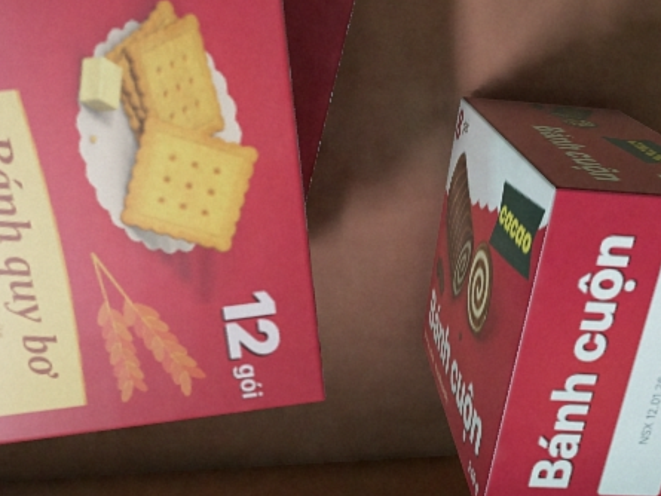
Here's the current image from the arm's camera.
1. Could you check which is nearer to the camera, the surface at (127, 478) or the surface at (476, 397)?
The surface at (476, 397).
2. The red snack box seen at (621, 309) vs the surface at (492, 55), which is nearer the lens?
The red snack box seen at (621, 309).
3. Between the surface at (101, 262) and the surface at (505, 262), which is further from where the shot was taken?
The surface at (505, 262).
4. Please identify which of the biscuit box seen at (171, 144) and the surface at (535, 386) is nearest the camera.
The biscuit box seen at (171, 144).
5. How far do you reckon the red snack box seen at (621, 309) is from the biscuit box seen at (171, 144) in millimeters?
About 121 mm.
